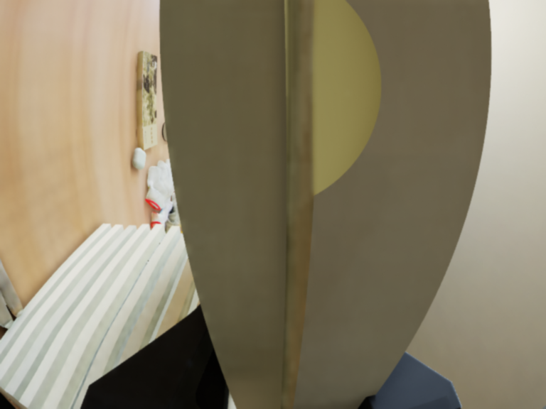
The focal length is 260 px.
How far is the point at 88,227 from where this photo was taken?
0.410m

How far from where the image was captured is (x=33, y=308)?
0.224 metres

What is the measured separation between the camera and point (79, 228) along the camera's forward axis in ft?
1.250

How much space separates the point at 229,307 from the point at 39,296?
0.399m

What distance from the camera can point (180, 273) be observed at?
0.348 metres

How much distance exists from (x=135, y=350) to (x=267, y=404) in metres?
0.208

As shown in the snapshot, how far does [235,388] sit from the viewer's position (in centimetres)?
6.6

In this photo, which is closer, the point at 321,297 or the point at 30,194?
the point at 321,297

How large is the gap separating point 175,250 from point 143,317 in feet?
0.448

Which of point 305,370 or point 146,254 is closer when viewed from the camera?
point 305,370

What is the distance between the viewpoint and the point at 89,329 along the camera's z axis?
21.8 cm

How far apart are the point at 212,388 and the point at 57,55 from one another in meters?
0.485

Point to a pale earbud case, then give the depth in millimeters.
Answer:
(138,157), 576 millimeters

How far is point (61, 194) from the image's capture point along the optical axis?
1.085ft

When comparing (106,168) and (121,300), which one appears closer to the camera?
(121,300)

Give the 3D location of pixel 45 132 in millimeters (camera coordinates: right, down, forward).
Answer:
(-350, -111, 277)

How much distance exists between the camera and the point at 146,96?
0.582 meters

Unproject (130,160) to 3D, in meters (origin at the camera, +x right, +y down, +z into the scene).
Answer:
(-0.355, -0.111, 0.570)
